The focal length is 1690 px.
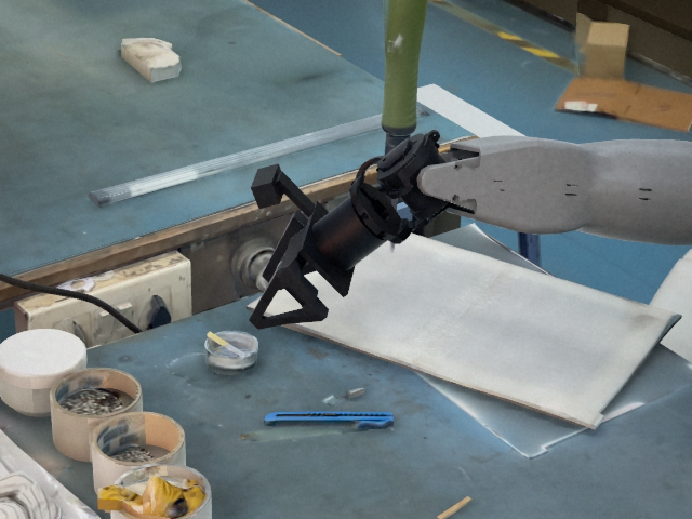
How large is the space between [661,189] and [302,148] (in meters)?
0.669

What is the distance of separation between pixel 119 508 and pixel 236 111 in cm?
94.2

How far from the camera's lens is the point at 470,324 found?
1.805m

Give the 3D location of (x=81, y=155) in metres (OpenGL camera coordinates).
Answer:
(-0.340, 0.134, -2.182)

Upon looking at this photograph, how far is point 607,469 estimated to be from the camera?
161.9cm

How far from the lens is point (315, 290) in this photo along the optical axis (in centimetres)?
165.3

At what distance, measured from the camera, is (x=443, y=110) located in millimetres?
2911

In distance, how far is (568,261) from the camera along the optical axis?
3560 millimetres

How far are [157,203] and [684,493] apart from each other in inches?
30.87

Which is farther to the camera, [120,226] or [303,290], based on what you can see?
[120,226]

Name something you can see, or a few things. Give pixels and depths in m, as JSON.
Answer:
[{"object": "blue utility knife", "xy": [356, 423], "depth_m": 1.663}, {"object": "ribbed plastic rod", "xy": [161, 177], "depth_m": 2.108}]

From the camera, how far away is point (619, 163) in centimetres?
164.7

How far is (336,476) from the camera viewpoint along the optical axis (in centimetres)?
159.9

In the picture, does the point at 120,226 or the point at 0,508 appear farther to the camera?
the point at 120,226

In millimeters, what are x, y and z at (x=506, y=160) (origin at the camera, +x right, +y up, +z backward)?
(152, 94, -1607)

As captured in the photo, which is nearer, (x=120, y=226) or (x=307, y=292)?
(x=307, y=292)

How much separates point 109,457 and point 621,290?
2084 millimetres

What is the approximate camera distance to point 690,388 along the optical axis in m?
1.744
